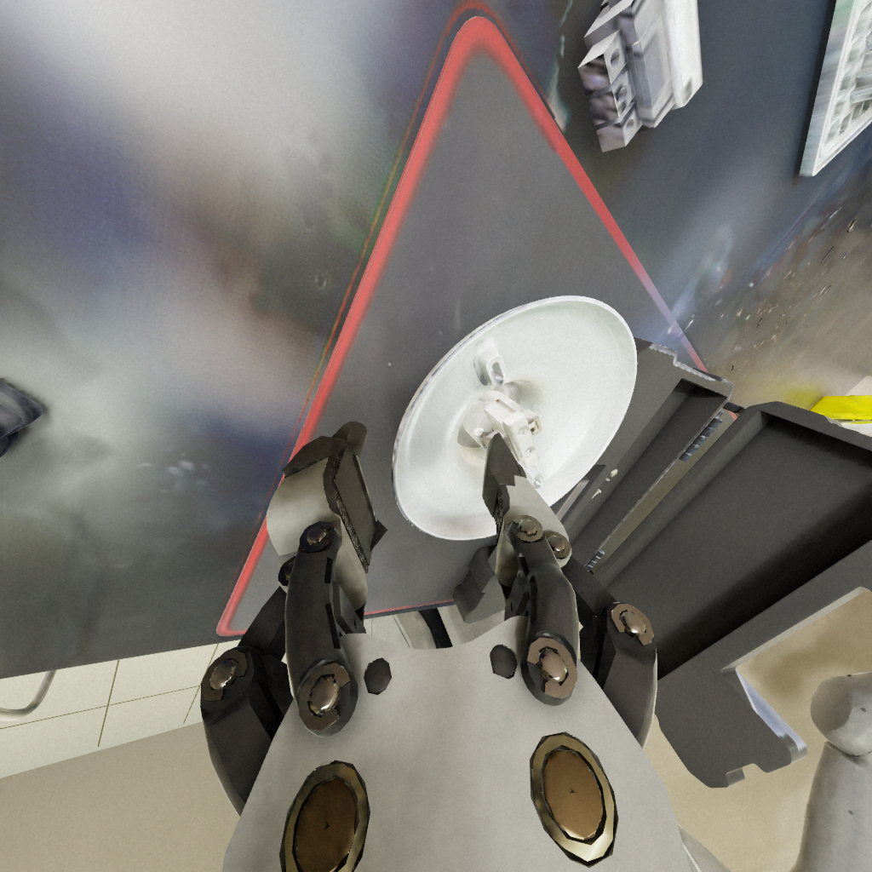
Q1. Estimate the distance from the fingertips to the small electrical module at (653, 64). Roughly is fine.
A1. 16 cm

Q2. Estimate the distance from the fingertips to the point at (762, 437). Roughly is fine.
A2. 33 cm

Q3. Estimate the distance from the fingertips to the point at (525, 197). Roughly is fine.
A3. 12 cm

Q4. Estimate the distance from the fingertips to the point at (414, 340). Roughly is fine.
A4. 6 cm

